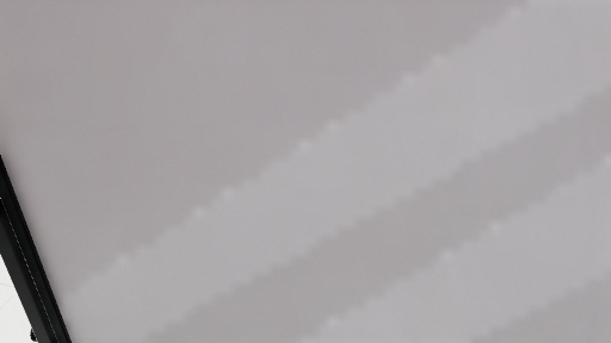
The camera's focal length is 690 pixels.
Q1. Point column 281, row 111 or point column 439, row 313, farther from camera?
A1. point column 439, row 313

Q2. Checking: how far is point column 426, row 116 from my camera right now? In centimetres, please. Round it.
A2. 64 centimetres

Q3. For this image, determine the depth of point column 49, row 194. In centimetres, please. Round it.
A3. 77 centimetres

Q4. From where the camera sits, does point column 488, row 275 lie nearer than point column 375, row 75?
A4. nope

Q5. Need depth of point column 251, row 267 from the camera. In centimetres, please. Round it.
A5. 79 centimetres

